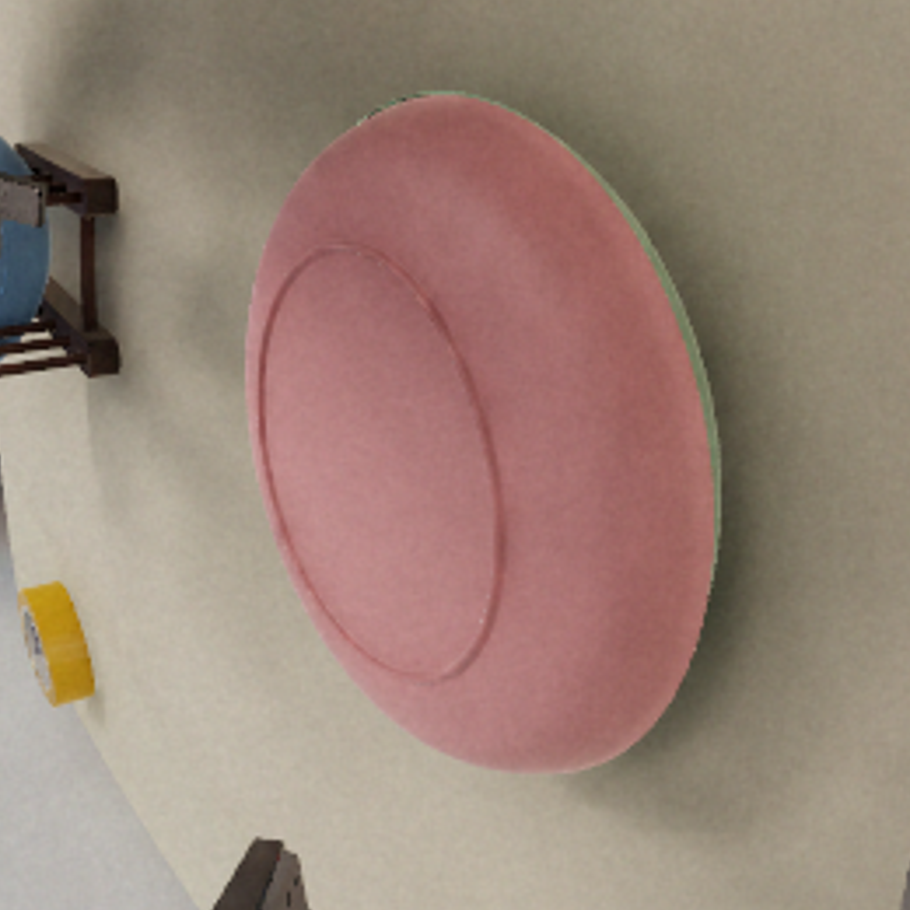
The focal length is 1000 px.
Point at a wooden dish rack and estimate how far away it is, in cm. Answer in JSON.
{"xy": [61, 309], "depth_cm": 60.2}
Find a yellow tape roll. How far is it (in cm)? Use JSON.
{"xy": [54, 628], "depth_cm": 74.7}
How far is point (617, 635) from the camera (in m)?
0.205
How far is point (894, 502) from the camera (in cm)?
20.6
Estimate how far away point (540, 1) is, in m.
0.265
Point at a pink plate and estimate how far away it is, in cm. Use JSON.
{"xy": [498, 428], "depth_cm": 21.0}
